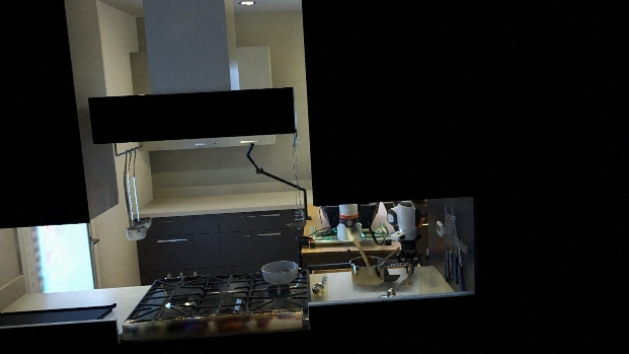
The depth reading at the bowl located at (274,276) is 2.50m.
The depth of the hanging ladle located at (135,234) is 2.23m.
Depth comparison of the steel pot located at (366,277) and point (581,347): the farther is the steel pot located at (366,277).
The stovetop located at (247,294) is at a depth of 2.47m.
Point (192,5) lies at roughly 1.93m from the camera.
